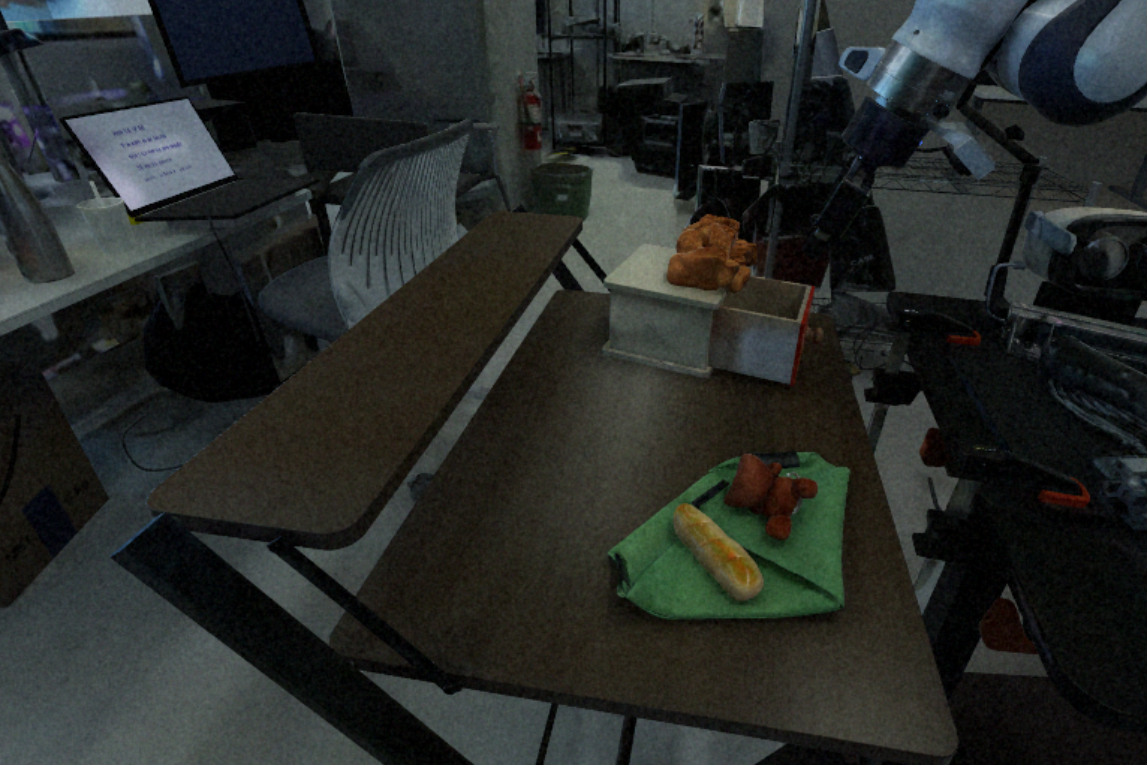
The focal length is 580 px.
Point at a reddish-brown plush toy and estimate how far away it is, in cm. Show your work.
Pixel: (758, 488)
Endpoints: (733, 479), (797, 511)
Size in pixels = √((797 - 733)² + (511 - 479)²) = 72 px
Physical size ≈ 6.2 cm
Depth = focal length × physical size / size in pixels = 580 × 6.2 / 72 = 49.9 cm
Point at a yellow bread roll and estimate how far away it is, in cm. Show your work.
Pixel: (689, 520)
Endpoints: (676, 508), (757, 594)
Size in pixels = √((757 - 676)² + (594 - 508)²) = 118 px
Physical size ≈ 9.7 cm
Depth = focal length × physical size / size in pixels = 580 × 9.7 / 118 = 47.7 cm
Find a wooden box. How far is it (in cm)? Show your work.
Pixel: (661, 324)
Endpoints: (609, 295), (820, 344)
Size in pixels = √((820 - 609)² + (344 - 295)²) = 217 px
Physical size ≈ 27.6 cm
Depth = focal length × physical size / size in pixels = 580 × 27.6 / 217 = 73.8 cm
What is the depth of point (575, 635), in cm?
43.8
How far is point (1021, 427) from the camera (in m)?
0.567
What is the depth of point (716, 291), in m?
0.722
